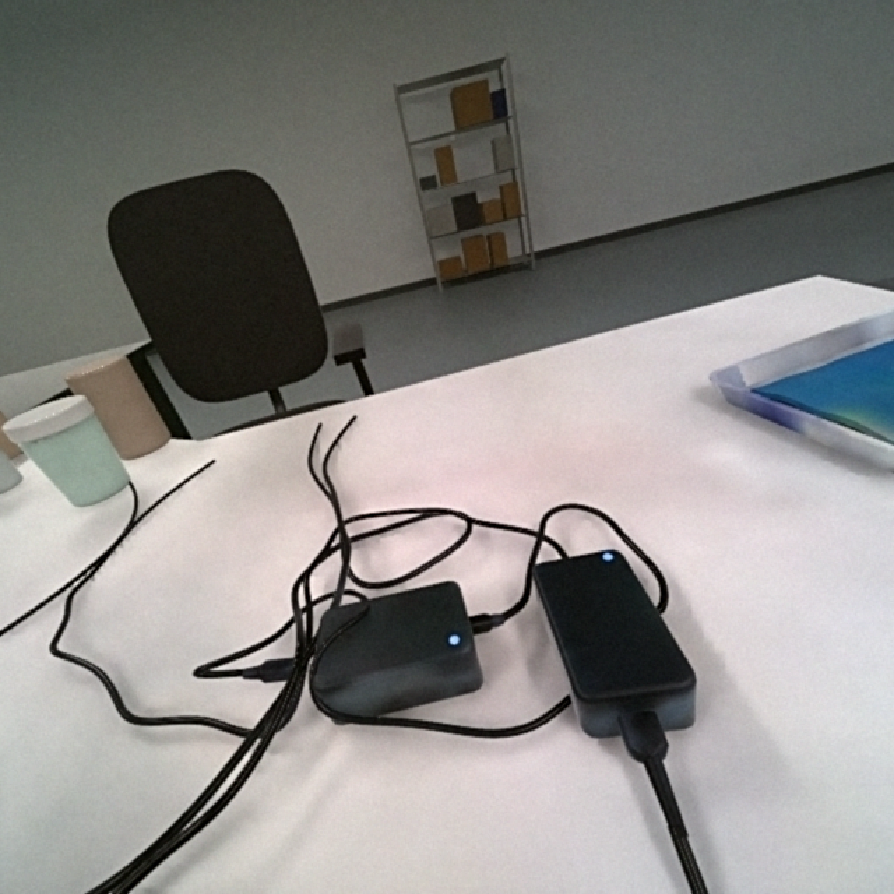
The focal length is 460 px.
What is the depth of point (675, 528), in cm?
31.3
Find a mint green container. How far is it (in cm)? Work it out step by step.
Location: (78, 475)
Endpoints: (40, 405), (94, 504)
Size in the image = √((94 − 40)² + (504 − 405)²) = 113 px
True size ≈ 12.7 cm
Distance from the camera = focal length × true size / size in the image = 460 × 12.7 / 113 = 51.7 cm
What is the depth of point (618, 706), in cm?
19.6
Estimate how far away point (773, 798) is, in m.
0.181
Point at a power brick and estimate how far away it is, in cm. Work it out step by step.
Location: (618, 612)
Endpoints: (585, 553), (641, 710)
Size in the image = √((641 − 585)² + (710 − 553)²) = 167 px
True size ≈ 8.3 cm
Distance from the camera = focal length × true size / size in the image = 460 × 8.3 / 167 = 22.9 cm
